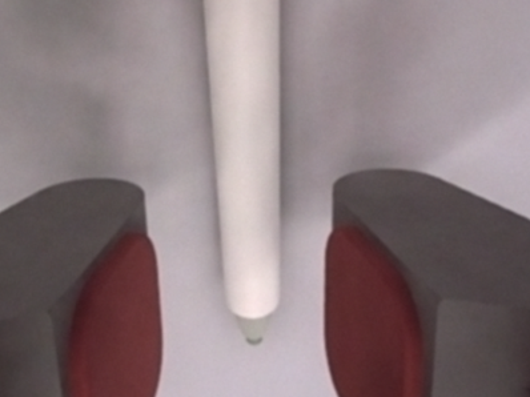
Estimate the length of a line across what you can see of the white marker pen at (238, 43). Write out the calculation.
Physical size ≈ 1.2 cm
Endpoints: (206, 44), (279, 43)
Size in the image = sqrt((279 - 206)^2 + (44 - 43)^2) = 73 px
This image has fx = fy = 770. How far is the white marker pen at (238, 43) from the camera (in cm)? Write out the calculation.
Distance from the camera = focal length * physical size / size in the image = 770 * 1.2 / 73 = 12.7 cm
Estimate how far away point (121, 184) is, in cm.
13.1
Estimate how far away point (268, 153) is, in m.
0.144
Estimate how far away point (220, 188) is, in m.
0.152
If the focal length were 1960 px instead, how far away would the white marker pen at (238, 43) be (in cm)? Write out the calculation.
Distance from the camera = focal length * physical size / size in the image = 1960 * 1.2 / 73 = 32.2 cm
